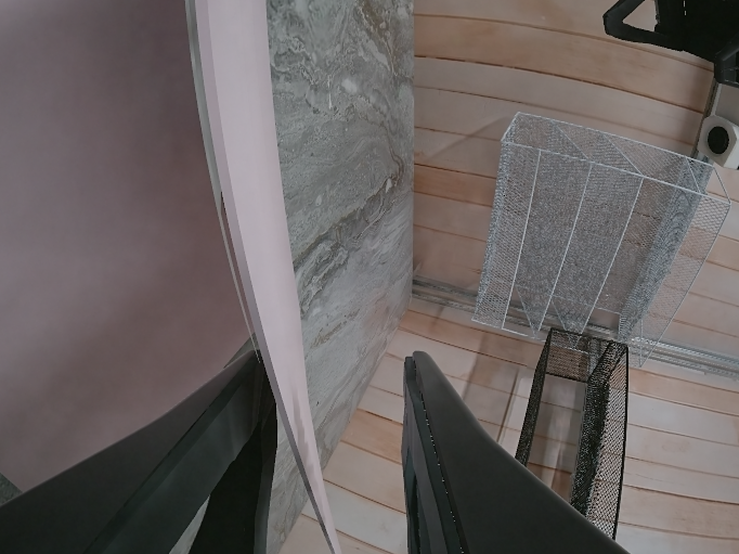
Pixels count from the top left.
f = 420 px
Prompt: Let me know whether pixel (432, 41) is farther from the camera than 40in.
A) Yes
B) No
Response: B

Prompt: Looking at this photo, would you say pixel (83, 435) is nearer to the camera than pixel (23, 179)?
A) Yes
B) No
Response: B

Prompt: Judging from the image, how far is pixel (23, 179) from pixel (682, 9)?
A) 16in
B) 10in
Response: A

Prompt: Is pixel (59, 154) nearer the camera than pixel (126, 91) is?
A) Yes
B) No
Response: A

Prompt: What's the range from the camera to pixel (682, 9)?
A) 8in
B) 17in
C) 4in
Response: A

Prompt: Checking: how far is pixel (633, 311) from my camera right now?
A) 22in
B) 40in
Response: A

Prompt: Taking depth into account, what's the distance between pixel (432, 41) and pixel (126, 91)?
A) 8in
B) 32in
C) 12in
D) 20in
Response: D

